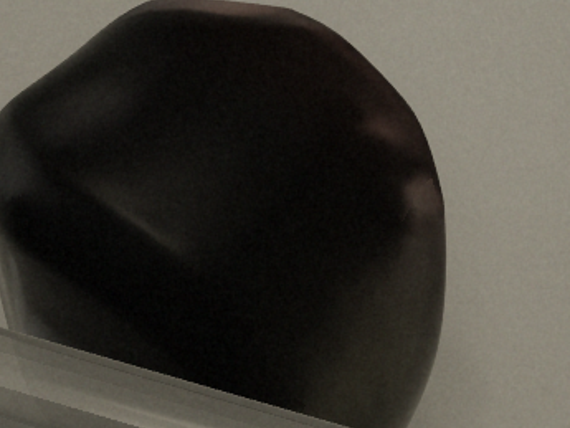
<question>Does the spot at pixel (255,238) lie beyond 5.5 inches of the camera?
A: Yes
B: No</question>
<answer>A</answer>
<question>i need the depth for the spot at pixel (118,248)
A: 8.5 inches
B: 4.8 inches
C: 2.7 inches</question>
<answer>A</answer>
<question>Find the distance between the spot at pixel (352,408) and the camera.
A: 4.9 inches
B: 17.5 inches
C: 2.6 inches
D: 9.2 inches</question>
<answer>D</answer>
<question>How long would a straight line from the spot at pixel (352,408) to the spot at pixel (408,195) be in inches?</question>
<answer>1.1 inches</answer>
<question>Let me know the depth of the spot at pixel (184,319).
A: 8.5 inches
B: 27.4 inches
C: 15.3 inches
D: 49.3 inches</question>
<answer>A</answer>
